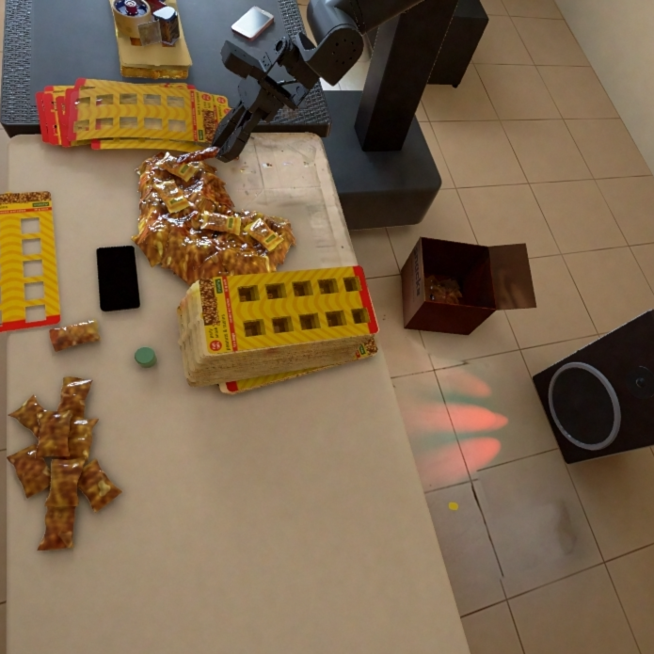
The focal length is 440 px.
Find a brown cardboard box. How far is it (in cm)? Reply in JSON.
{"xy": [480, 270], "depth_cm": 188.5}
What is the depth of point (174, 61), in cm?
113.4
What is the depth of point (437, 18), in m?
1.362
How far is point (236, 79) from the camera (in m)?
1.200
